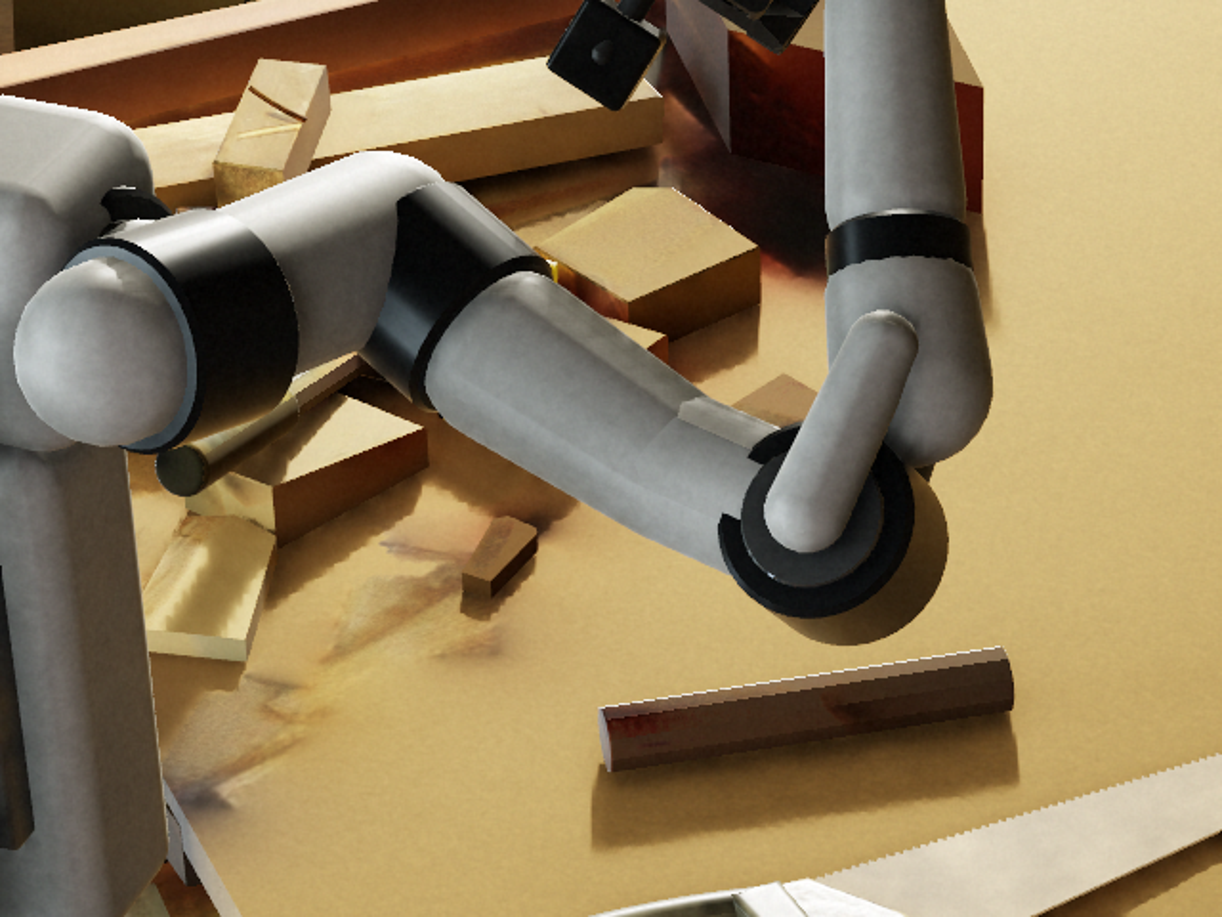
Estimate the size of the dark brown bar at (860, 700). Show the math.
Physical span ≈ 22.3 cm
Edge pixels: (599, 740), (1013, 677)
Span in pixels = √((1013 - 599)² + (740 - 677)²) = 419 px
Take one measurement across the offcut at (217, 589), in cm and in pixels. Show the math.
Physical span ≈ 6.5 cm
Edge pixels: (155, 571), (263, 604)
Span in pixels = √((263 - 155)² + (604 - 571)²) = 113 px
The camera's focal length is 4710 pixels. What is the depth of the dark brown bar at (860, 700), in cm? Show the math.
Distance from the camera = focal length × physical span / span in pixels = 4710 × 22.3 / 419 = 250.7 cm
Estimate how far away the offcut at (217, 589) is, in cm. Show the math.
Distance from the camera = focal length × physical span / span in pixels = 4710 × 6.5 / 113 = 270.9 cm
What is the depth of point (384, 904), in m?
2.392
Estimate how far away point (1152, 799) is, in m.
2.430
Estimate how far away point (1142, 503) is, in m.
2.666
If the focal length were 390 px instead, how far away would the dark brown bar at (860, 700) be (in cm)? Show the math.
Distance from the camera = focal length × physical span / span in pixels = 390 × 22.3 / 419 = 20.8 cm
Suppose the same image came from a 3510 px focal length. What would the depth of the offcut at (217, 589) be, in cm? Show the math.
Distance from the camera = focal length × physical span / span in pixels = 3510 × 6.5 / 113 = 201.9 cm
